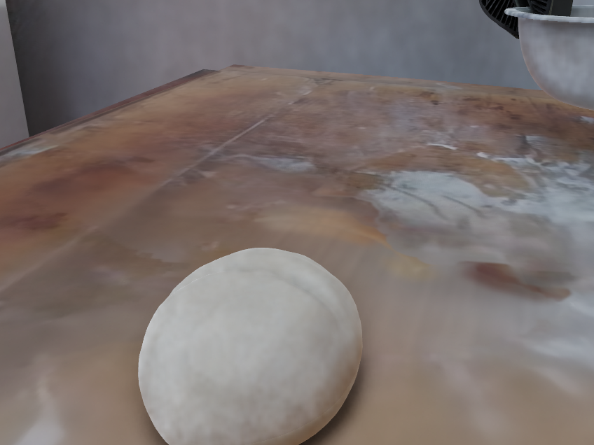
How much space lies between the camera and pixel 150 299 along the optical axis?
0.204 m

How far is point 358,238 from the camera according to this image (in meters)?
0.247

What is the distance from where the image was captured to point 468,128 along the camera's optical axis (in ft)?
1.306

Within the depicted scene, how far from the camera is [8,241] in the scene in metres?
0.242

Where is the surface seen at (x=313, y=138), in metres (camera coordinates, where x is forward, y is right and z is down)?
(0.373, 0.010, -0.053)

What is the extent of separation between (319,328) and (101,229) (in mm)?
143

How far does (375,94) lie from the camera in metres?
0.483

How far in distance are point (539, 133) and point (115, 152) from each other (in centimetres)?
27.1

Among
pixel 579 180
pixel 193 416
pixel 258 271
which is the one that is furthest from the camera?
pixel 579 180

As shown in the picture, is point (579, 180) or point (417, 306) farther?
point (579, 180)

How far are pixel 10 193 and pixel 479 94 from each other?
1.201 ft

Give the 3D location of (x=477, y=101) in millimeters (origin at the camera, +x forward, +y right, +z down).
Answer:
(468, 144, -97)

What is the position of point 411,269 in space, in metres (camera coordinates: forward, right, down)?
(0.224, 0.044, 0.018)

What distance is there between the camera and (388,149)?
1.165ft

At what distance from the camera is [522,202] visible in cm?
28.5

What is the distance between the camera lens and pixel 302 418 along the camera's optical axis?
133mm

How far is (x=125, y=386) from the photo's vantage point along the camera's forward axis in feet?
0.539

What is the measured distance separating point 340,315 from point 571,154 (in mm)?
262

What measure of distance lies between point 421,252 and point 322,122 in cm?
19.1

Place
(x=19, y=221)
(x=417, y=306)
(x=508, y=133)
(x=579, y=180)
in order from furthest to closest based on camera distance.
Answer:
(x=508, y=133), (x=579, y=180), (x=19, y=221), (x=417, y=306)

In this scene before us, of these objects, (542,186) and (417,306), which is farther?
(542,186)

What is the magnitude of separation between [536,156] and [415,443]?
250 mm

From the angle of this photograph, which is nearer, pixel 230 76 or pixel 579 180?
pixel 579 180
